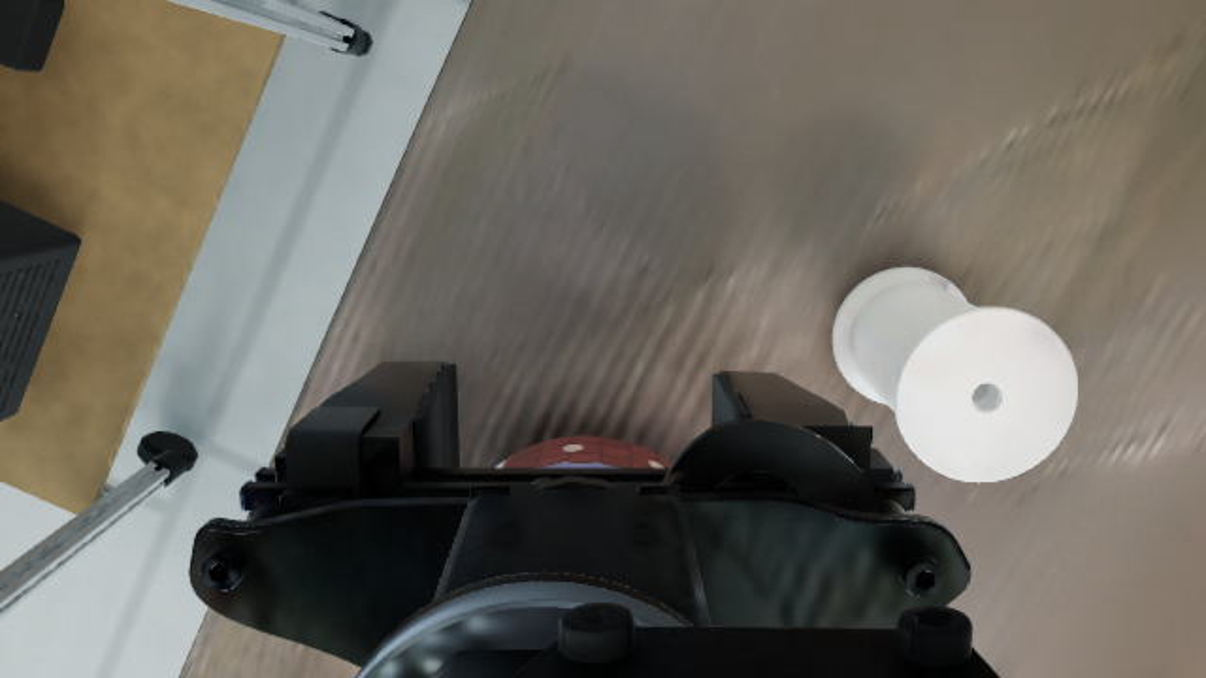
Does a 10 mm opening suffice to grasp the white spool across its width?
No.

